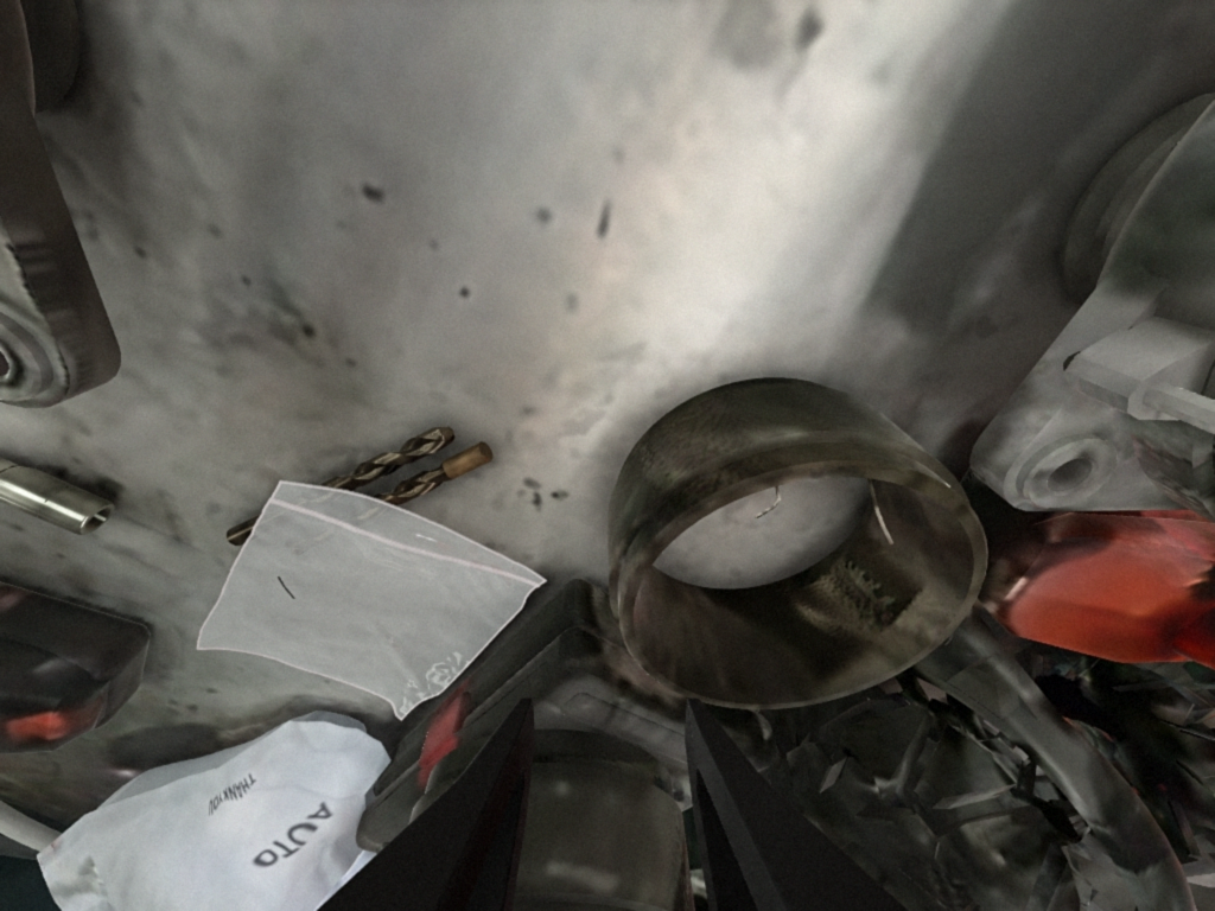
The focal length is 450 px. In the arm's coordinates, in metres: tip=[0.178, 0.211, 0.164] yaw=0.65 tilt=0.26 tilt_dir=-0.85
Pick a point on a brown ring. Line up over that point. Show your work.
Brown ring: pixel (915, 528)
Spot straight below the gripper: (605, 508)
Offset right in the image ≈ 0.106 m
Offset up in the image ≈ 0.016 m, after correcting for the viewing angle (in raw pixels, the point is below the landing spot)
Image right, in the arm's axes = (cos(yaw), sin(yaw)) = (cos(0.65), sin(0.65)) = (0.796, 0.605)
Image up, in the arm's axes = (-sin(yaw), cos(yaw)) = (-0.605, 0.796)
Move = offset right × image right + offset up × image up = 0.106 × (0.796, 0.605) + 0.016 × (-0.605, 0.796) = (0.075, 0.077) m
New position = tip + move = (0.178, 0.211) + (0.075, 0.077) = (0.253, 0.288) m
Length of the move = √(0.075² + 0.077²) = 0.107 m
Lined up to begin with (within 0.02 m)? 0.107 ≥ 0.02, so no
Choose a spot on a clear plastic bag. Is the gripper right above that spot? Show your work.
Clear plastic bag: pixel (310, 545)
Spot straight below the gripper: (605, 508)
Offset right in the image ≈ -0.118 m
Offset up in the image ≈ -0.007 m
Image right, in the arm's axes = (cos(yaw), sin(yaw)) = (cos(0.65), sin(0.65)) = (0.796, 0.605)
Image up, in the arm's axes = (-sin(yaw), cos(yaw)) = (-0.605, 0.796)
Move = offset right × image right + offset up × image up = -0.118 × (0.796, 0.605) + (-0.007) × (-0.605, 0.796) = (-0.090, -0.077) m
New position = tip + move = (0.178, 0.211) + (-0.090, -0.077) = (0.088, 0.134) m
Length of the move = √((-0.090)² + (-0.077)²) = 0.118 m
Lined up (within 0.02 m)? 0.118 ≥ 0.02, so no
